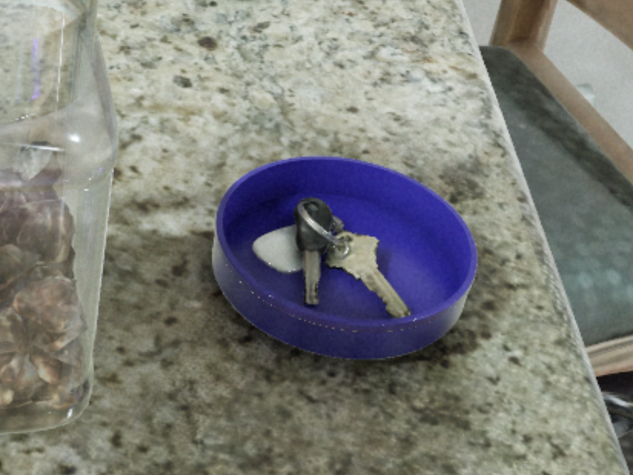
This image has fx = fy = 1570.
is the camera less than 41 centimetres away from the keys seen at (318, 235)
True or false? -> false
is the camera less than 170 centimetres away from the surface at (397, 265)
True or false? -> true
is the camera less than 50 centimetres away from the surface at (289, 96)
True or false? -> false
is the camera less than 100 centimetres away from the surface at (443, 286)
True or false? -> true
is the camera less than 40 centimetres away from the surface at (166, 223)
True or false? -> false
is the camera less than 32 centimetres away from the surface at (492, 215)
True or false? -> false
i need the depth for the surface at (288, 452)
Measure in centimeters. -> approx. 60.7 centimetres
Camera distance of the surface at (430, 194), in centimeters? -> approx. 71.7 centimetres
